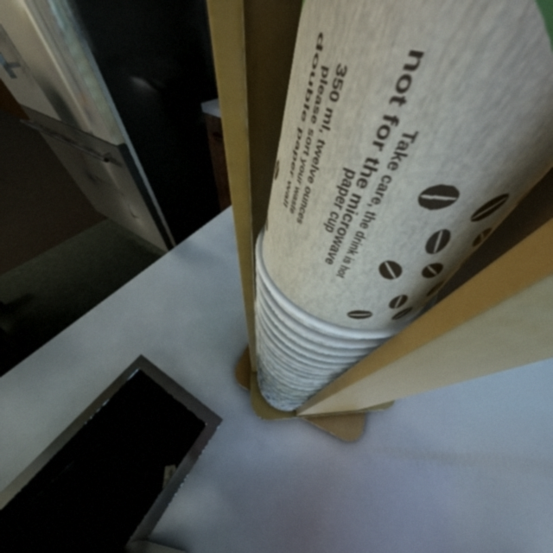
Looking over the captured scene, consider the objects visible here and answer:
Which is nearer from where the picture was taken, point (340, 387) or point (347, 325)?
point (347, 325)

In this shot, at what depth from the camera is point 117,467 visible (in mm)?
433

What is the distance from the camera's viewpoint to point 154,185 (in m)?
1.239

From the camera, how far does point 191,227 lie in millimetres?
1646

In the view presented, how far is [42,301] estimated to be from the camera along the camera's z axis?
1.356 m

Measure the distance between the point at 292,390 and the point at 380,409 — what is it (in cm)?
21.8

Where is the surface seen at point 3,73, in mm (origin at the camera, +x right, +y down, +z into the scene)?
(-1426, -1060, 1108)

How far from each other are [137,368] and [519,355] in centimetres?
45.0

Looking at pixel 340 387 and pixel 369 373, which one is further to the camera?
pixel 340 387

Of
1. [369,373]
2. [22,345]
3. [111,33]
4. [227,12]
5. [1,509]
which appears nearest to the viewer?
[227,12]

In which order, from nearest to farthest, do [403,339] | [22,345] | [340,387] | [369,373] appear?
[403,339]
[369,373]
[340,387]
[22,345]

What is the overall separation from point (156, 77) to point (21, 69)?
0.628m

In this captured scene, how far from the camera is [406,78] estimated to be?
0.111 feet

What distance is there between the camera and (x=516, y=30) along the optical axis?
2.7 centimetres

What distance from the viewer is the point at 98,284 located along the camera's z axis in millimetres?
1454

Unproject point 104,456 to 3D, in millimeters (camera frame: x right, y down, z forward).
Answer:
(-355, 373, 439)

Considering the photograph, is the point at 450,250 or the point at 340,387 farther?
the point at 340,387

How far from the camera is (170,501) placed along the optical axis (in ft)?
0.881

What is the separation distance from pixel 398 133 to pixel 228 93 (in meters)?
0.052

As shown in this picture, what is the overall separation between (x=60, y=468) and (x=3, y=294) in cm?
180.5

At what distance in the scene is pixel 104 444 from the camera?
1.468 feet

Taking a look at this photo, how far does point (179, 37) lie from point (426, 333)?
1.587m

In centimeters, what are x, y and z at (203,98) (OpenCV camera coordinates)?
(-43.4, -105.5, 125.9)
